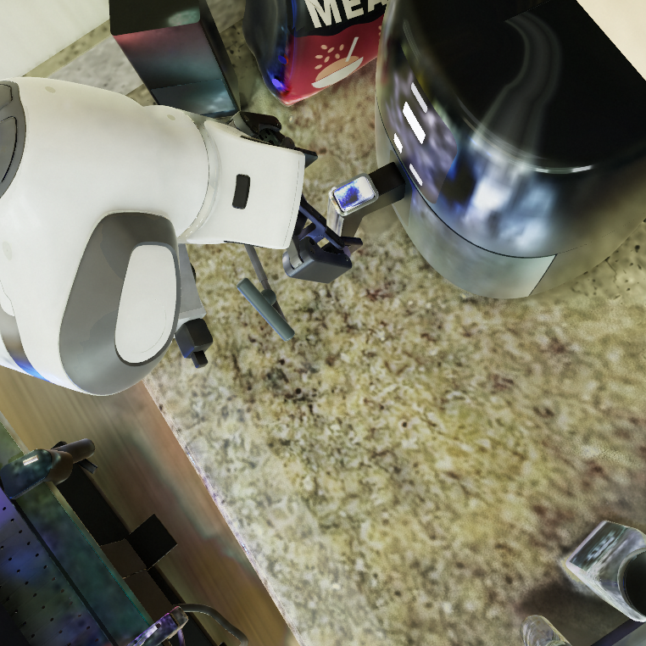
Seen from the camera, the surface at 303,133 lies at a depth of 85.9cm.
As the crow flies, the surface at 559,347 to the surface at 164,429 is 116.2cm.
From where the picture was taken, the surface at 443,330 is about 80.0cm away.
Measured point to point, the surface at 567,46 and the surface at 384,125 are 19.5cm apart.
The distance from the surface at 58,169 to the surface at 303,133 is 51.9cm.
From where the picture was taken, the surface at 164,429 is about 173.6cm away.
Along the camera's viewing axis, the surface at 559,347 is 78.4cm out.
